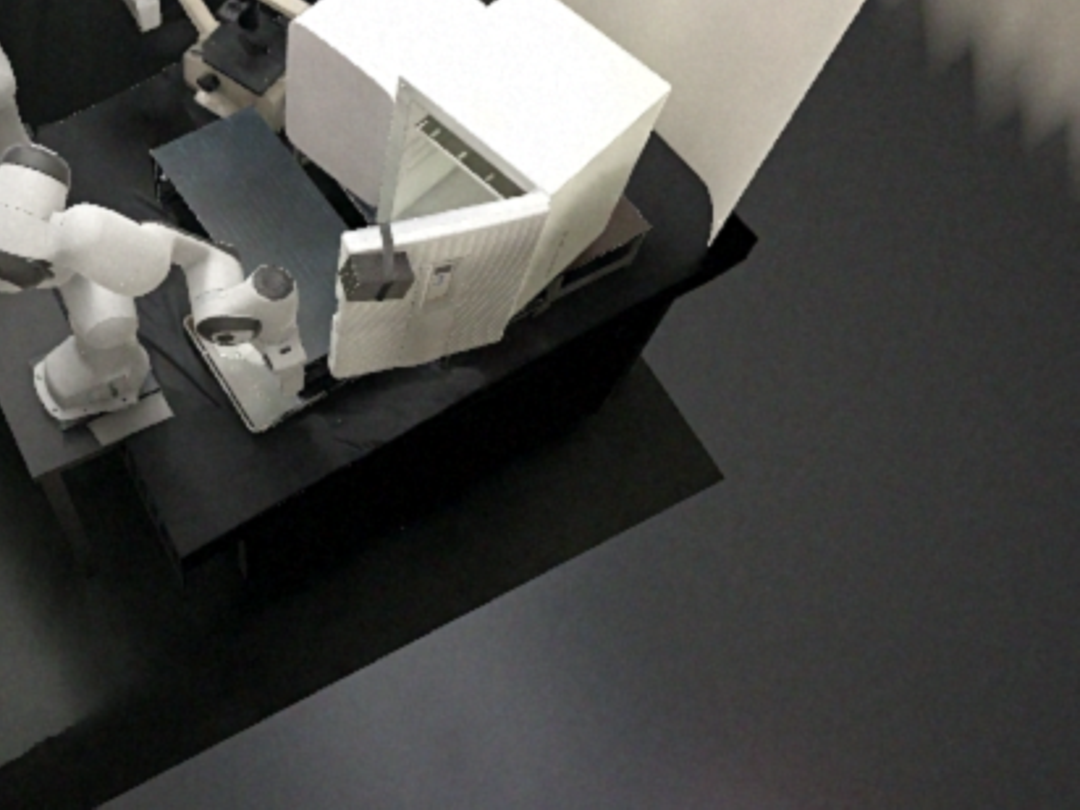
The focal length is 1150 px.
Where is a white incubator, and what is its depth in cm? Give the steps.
Position in the image: (499, 135)
Edge pixels: (400, 366), (568, 10)
Span in pixels = √((568 − 400)² + (366 − 10)²) = 394 px
True span ≈ 69.8 cm
Distance = focal length × true span ÷ span in pixels = 1150 × 69.8 ÷ 394 = 203.7 cm
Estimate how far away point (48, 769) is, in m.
2.651
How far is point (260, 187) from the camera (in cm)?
236.9
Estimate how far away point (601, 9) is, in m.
2.682
